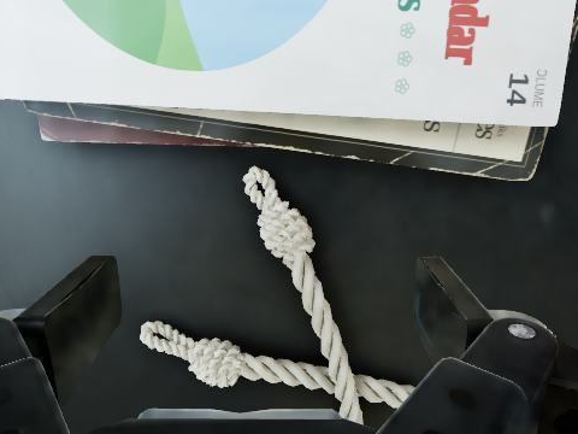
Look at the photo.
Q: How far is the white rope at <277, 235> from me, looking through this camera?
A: Roughly 6.8 in.
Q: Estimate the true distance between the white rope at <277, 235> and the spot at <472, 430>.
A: Roughly 5.0 in.
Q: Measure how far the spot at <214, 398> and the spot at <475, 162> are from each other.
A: Roughly 6.4 in.
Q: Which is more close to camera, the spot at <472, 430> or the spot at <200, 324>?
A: The spot at <472, 430>.
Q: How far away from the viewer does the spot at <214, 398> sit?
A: Roughly 8.5 in.
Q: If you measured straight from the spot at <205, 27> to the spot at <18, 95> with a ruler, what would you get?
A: Roughly 2.3 in.
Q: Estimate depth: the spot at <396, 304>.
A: Roughly 7.9 in.
